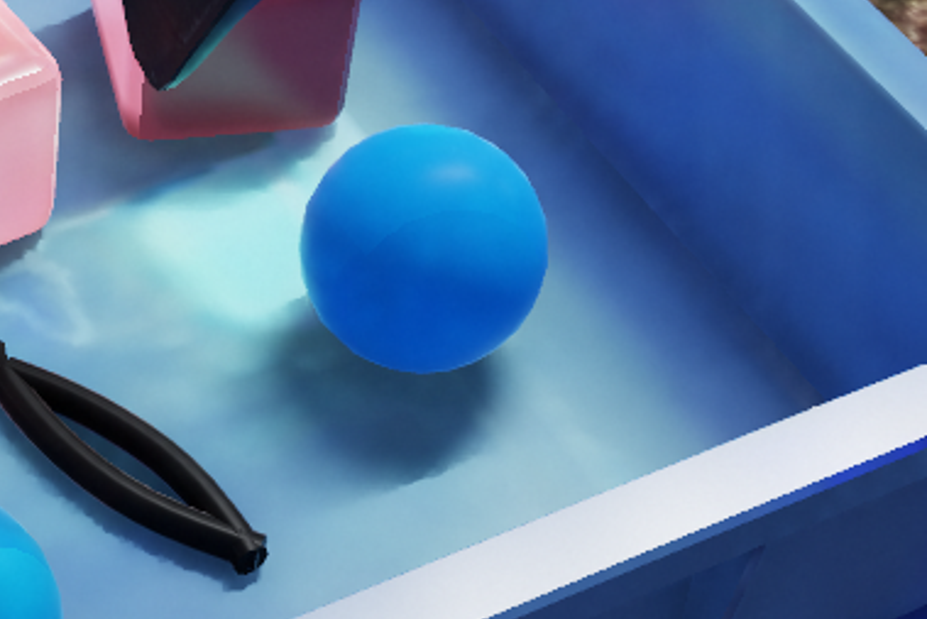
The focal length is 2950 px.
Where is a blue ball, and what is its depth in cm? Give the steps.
Position in the image: (419, 231)
Endpoints: (367, 359), (478, 137)
Apparent span = sqrt((478 - 367)^2 + (359 - 137)^2) = 248 px
Actual span ≈ 5.6 cm
Depth = focal length * actual span / apparent span = 2950 * 5.6 / 248 = 66.6 cm
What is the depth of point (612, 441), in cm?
67.0
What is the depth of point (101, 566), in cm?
63.5
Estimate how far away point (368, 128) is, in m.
0.741
